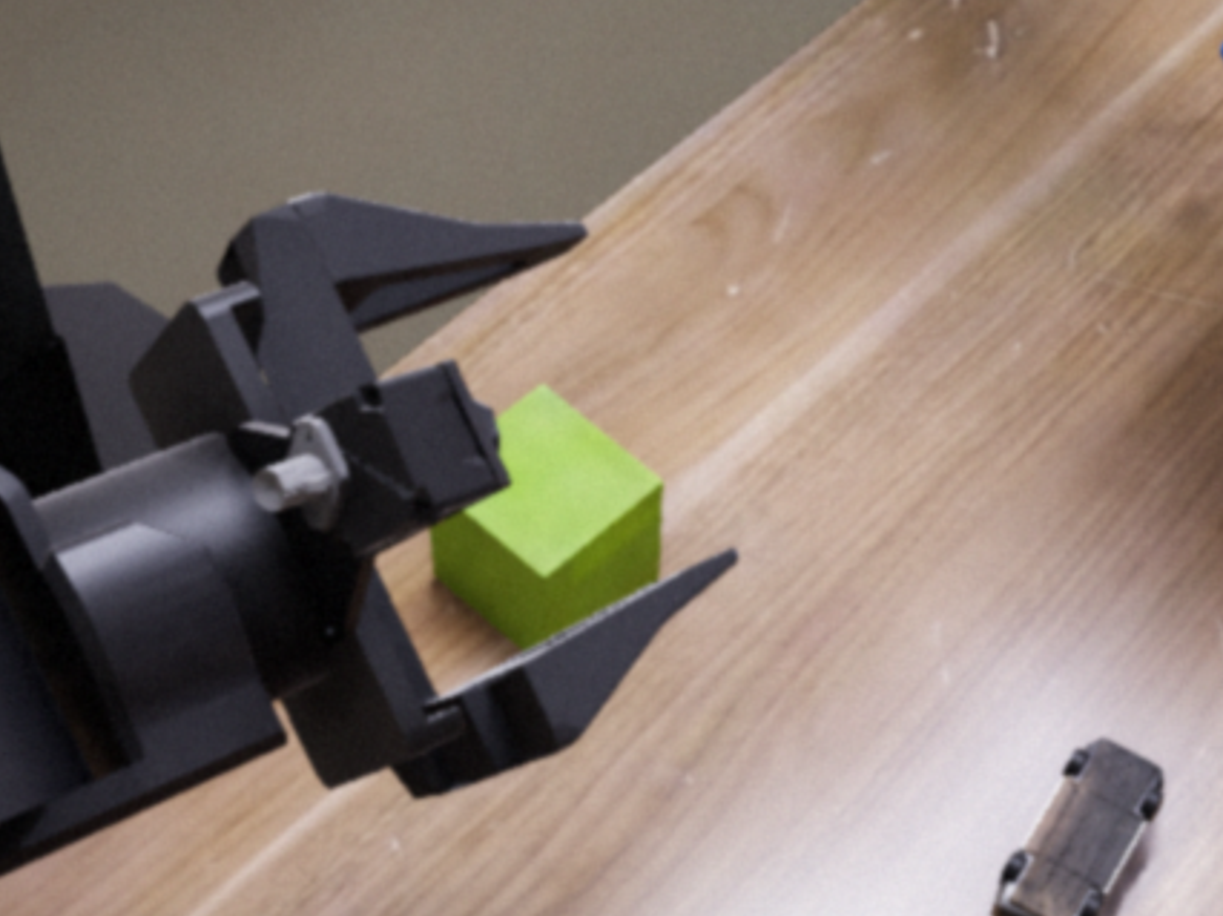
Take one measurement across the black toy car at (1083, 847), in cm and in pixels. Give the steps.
True size ≈ 3.0 cm
Edges: (1036, 820), (1122, 869)
Size in pixels = √((1122 − 1036)² + (869 − 820)²) = 99 px
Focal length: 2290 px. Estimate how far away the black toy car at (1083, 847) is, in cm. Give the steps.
Depth = focal length × true size / size in pixels = 2290 × 3.0 / 99 = 69.4 cm
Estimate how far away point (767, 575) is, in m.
0.771
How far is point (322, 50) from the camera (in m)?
2.101
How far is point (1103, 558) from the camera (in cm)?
78.9
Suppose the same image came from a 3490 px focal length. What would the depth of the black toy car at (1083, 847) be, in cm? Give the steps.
Depth = focal length × true size / size in pixels = 3490 × 3.0 / 99 = 105.8 cm
